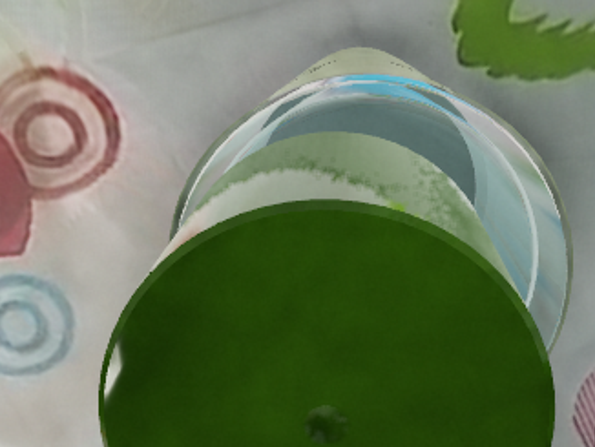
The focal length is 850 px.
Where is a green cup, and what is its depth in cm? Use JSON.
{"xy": [281, 281], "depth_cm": 9.0}
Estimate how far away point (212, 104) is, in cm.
20.1
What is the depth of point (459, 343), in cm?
9.2
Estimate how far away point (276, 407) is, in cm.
9.5
